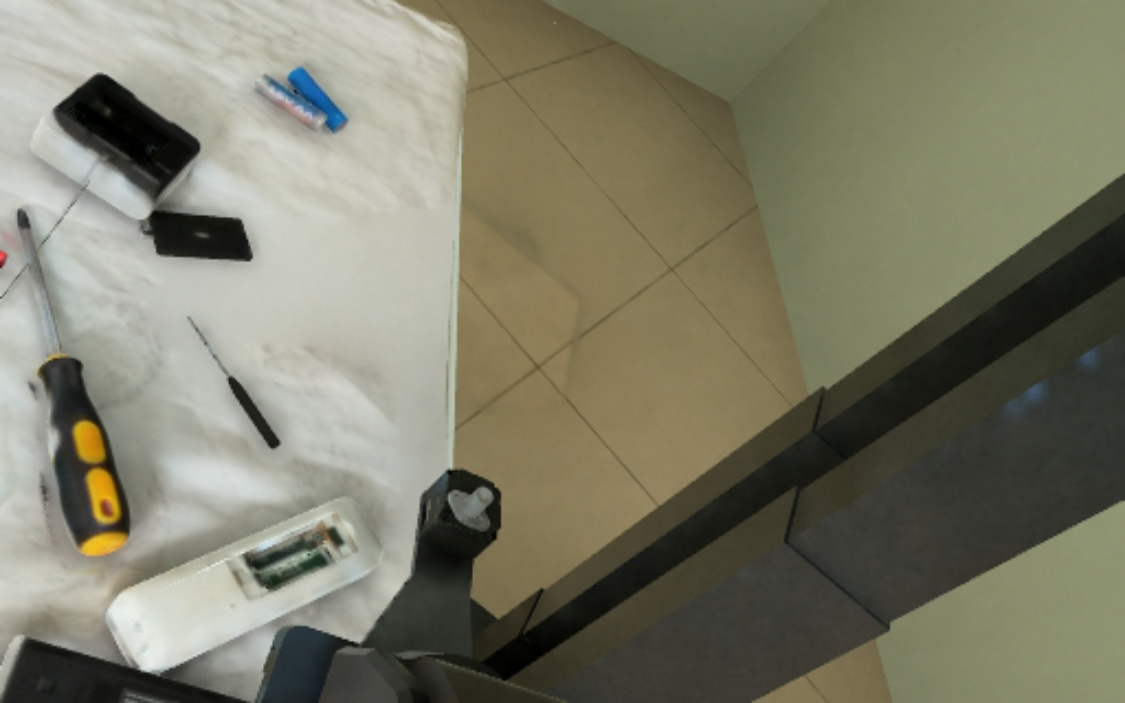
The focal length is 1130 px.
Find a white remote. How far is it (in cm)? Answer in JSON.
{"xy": [332, 548], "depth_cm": 56.7}
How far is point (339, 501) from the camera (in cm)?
57.8
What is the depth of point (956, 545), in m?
0.544
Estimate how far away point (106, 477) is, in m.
0.505
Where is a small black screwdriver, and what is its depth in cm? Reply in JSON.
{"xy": [251, 414], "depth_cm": 59.6}
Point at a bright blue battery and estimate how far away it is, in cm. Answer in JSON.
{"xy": [304, 80], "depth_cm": 76.2}
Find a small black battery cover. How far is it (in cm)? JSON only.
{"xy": [170, 233], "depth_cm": 63.3}
